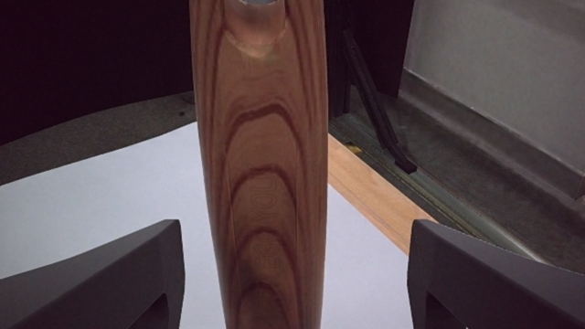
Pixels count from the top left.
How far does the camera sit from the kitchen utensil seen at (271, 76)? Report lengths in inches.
3.6 in
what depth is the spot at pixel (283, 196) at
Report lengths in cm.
10.5 cm
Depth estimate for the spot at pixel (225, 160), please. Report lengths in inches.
4.0 in
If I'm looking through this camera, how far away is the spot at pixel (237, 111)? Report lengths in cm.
9.5 cm
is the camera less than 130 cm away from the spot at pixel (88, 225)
Yes
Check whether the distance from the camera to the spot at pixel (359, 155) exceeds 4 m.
No
